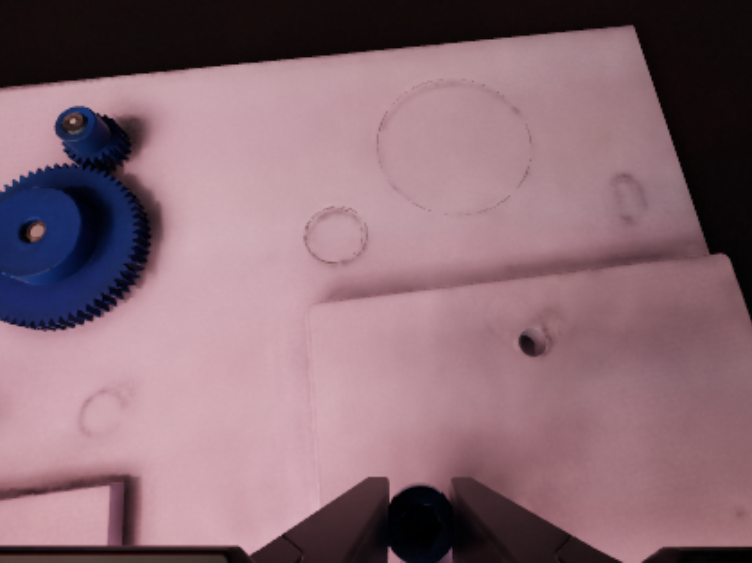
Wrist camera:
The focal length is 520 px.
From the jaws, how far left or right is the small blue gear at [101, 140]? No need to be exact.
Left: 12 cm.
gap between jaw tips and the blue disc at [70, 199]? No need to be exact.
16 cm.
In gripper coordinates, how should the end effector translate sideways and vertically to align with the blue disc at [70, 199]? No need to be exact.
Left: 12 cm and up: 7 cm.
